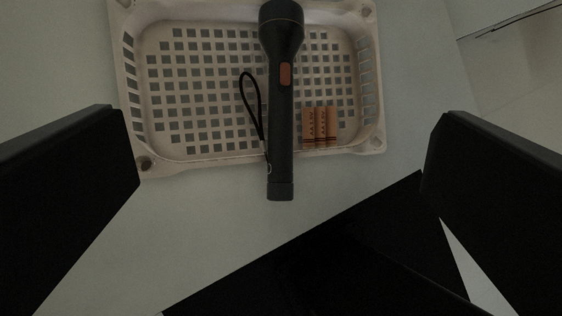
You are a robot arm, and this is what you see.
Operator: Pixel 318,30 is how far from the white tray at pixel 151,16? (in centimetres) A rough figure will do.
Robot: Around 19 cm, point to point.
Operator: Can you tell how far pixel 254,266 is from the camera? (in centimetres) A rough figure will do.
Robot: Somewhere near 47 cm.
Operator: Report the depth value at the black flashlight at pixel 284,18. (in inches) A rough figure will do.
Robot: Depth: 10 in.
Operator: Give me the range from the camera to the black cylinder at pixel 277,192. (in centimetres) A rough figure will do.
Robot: 26 cm or so.
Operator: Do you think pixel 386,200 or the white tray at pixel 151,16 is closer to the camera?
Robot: I'd say the white tray at pixel 151,16.
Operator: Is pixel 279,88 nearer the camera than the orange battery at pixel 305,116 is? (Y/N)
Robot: Y
